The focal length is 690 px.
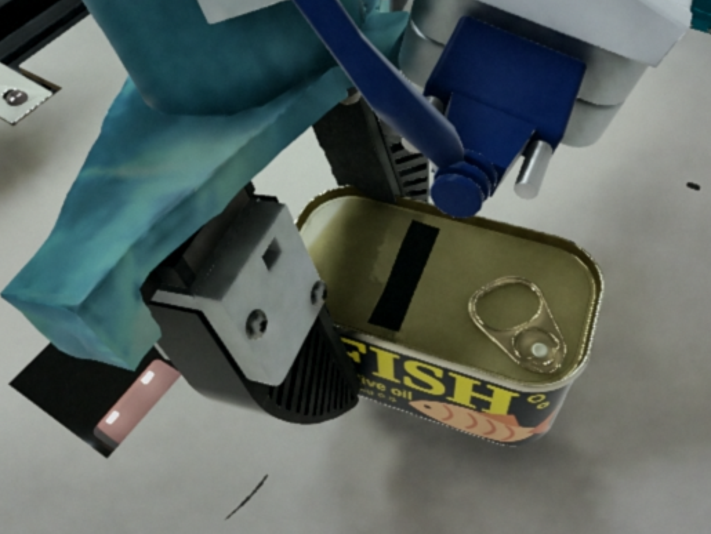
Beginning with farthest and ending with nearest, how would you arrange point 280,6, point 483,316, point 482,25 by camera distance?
1. point 483,316
2. point 280,6
3. point 482,25

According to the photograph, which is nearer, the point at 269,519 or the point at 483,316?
the point at 483,316

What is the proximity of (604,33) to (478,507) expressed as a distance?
19.4 cm

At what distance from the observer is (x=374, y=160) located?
222mm

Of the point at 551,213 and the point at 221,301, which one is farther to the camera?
the point at 551,213

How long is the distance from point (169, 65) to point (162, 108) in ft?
0.051

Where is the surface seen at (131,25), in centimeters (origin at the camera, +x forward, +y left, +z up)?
(13.6, 4.5, 4.8)

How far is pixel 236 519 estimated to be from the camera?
0.256 meters

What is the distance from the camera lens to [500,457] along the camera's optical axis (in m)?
0.267

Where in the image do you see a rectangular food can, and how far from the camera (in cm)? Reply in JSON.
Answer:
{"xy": [434, 308], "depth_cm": 21.0}

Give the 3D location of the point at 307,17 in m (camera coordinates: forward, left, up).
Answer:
(0.087, 0.006, 0.032)

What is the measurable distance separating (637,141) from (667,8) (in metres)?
0.283

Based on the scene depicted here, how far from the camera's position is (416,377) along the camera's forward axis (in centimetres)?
21.3

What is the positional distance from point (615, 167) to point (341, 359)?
0.693 ft

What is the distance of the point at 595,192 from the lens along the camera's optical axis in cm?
34.4

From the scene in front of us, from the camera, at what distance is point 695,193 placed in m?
0.342

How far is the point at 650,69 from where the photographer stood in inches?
15.65

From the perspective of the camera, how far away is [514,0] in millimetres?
109
